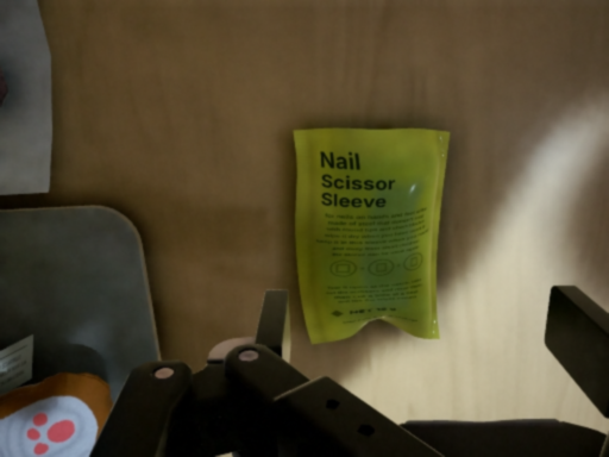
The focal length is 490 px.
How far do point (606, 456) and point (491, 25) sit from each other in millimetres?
174

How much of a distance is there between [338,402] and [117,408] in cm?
4.4

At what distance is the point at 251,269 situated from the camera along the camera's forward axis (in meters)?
0.235

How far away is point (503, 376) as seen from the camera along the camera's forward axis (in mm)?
251

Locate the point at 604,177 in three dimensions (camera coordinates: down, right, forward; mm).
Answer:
(-22, 133, 219)

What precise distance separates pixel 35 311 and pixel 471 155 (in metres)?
0.216

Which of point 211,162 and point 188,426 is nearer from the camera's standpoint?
point 188,426

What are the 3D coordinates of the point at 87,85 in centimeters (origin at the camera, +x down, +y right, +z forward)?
(-6.1, -9.3, 21.0)

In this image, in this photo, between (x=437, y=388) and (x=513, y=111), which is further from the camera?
(x=437, y=388)

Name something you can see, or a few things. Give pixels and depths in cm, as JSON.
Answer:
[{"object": "yellow-green packet", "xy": [369, 208], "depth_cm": 20.5}]

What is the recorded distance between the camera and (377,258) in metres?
0.211

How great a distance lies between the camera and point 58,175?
22.2 cm

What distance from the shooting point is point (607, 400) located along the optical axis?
4.92 inches

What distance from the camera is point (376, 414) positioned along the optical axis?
0.283 ft

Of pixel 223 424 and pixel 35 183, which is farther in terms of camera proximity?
pixel 35 183

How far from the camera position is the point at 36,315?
0.775 ft

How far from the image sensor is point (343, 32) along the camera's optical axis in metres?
0.202

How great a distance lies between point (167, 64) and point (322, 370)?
163mm
